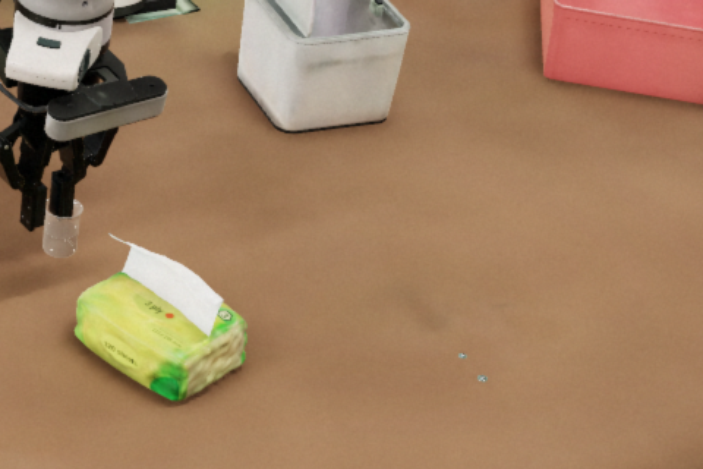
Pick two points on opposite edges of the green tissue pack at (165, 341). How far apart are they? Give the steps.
Real size ≈ 15.8 cm
Endpoints: (76, 314), (241, 364)
Size in pixels = √((241 - 76)² + (364 - 314)²) = 172 px
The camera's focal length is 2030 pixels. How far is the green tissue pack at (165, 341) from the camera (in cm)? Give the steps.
Distance from the camera = focal length · real size / size in pixels = 2030 · 15.8 / 172 = 186.5 cm
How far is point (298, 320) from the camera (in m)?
1.962
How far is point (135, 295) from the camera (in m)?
1.858
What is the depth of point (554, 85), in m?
2.407
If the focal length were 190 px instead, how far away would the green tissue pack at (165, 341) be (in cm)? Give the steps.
Distance from the camera = focal length · real size / size in pixels = 190 · 15.8 / 172 = 17.5 cm
